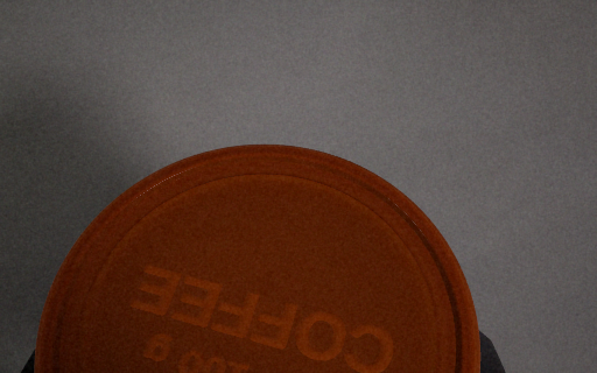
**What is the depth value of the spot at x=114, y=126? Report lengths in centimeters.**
approximately 30.7 centimeters

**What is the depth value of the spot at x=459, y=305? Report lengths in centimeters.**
approximately 11.5 centimeters

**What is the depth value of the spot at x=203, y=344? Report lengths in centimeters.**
approximately 11.3 centimeters

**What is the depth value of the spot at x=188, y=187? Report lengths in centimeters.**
approximately 12.8 centimeters

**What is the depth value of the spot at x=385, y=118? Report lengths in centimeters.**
approximately 30.8 centimeters

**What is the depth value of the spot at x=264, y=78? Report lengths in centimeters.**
approximately 32.1 centimeters

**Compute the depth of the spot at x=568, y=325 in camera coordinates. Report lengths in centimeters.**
approximately 25.8 centimeters

